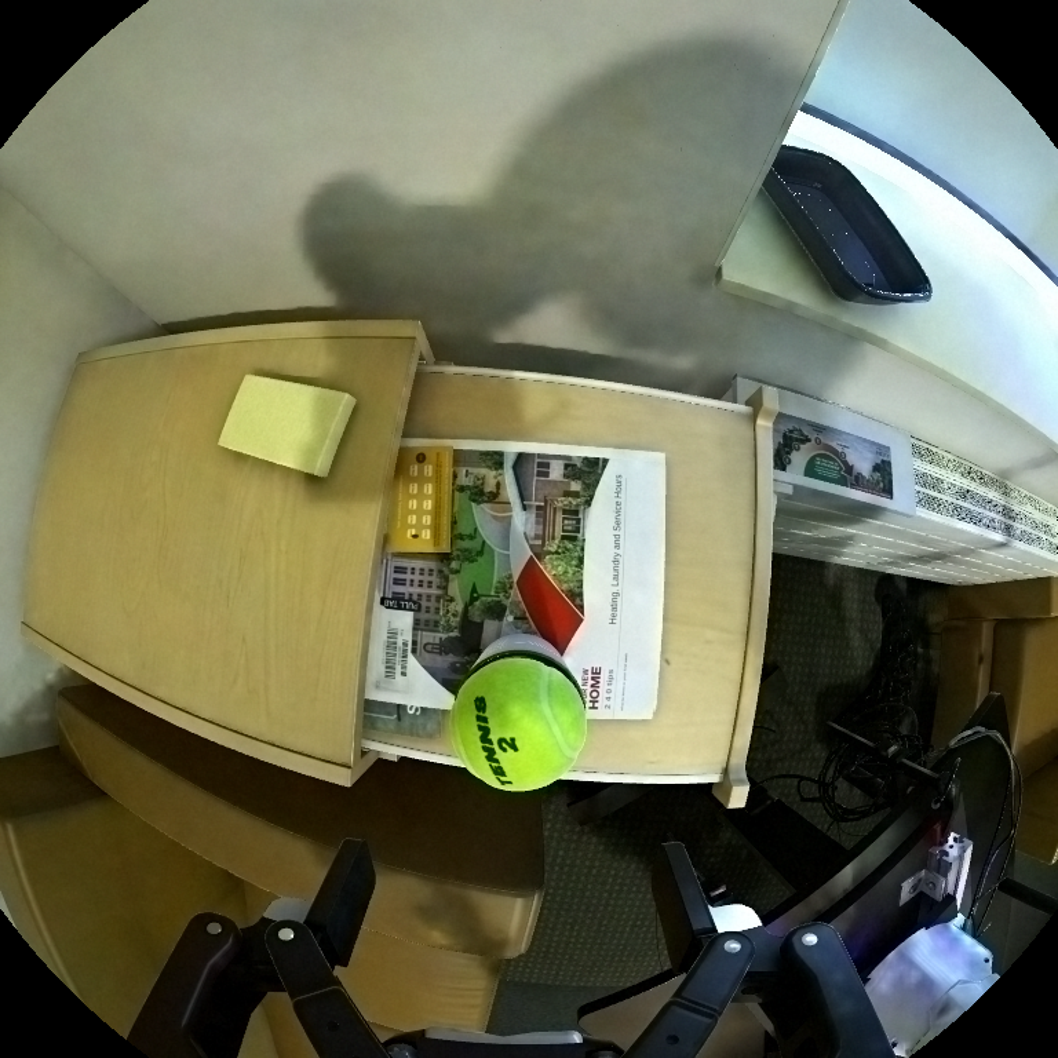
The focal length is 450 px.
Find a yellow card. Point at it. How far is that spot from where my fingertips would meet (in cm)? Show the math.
Where the fingertips would meet: at (512, 842), depth ≈ 12.1 cm
Yellow card: at (412, 514), depth ≈ 36.1 cm
Forward = object depth − fingertip depth = 36.1 − 12.1 = 24.0 cm
Right of the fingertips ≈ -9.0 cm
Down from the fingertips ≈ -11.4 cm
Total distance = √(forward² + right² + down²) = √(24.0² + (-9.0)² + (-11.4)²) = 28.1 cm
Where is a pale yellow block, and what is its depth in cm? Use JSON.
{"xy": [309, 415], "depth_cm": 32.2}
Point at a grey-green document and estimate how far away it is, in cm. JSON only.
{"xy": [418, 718], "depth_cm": 33.9}
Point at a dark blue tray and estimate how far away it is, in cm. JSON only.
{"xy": [868, 243], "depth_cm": 32.6}
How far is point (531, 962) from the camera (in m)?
0.881
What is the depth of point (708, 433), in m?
0.379
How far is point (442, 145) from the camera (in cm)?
24.2
